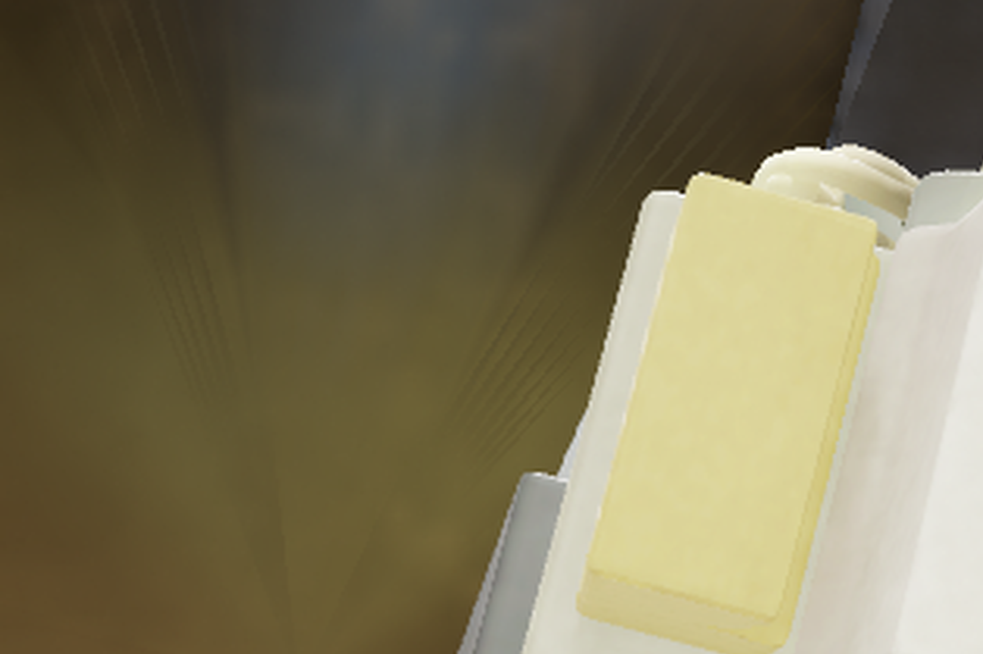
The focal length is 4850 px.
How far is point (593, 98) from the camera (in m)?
1.926
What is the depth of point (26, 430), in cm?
184.4
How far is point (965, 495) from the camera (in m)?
1.095
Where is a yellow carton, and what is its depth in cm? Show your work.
Pixel: (781, 264)
Edges: (675, 641), (792, 197)
Span in pixels = √((792 − 675)² + (641 − 197)²) = 459 px
Actual span ≈ 10.6 cm
Depth = focal length × actual span ÷ span in pixels = 4850 × 10.6 ÷ 459 = 112.0 cm
